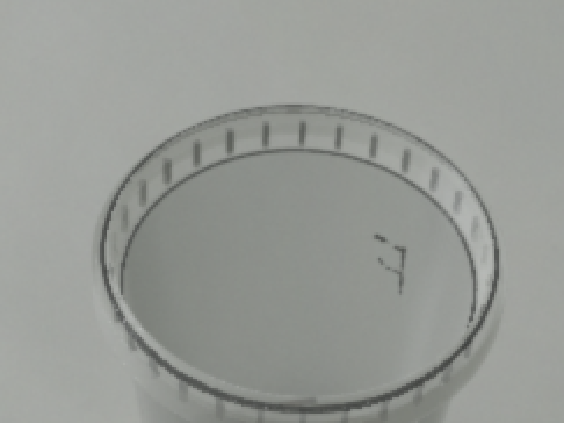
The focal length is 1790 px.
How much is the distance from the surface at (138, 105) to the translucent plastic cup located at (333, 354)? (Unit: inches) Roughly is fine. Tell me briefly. That's roughly 6 in.
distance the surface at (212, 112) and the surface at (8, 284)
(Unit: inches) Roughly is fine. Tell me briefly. About 4 in, straight-line.
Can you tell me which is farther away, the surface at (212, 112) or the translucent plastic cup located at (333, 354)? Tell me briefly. The surface at (212, 112) is the farther one.
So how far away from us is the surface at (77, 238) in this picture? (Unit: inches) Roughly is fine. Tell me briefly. The depth is 25 in.
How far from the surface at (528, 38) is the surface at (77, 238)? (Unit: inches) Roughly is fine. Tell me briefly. About 8 in apart.
